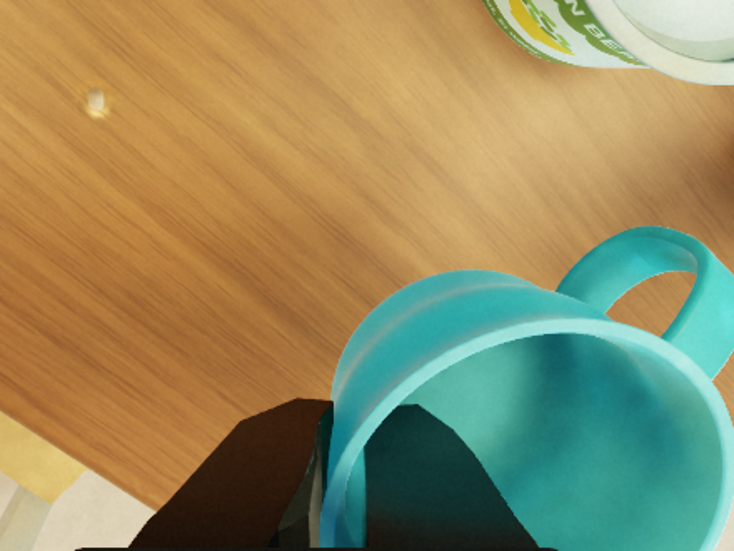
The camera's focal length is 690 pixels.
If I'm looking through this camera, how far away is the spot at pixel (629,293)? 19.1 centimeters
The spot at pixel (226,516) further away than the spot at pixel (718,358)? No
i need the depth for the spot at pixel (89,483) 96.2 centimeters
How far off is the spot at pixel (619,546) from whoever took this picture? 11.0 centimeters
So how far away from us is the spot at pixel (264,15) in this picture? 15.5 centimeters
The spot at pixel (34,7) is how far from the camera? 14.8 centimeters
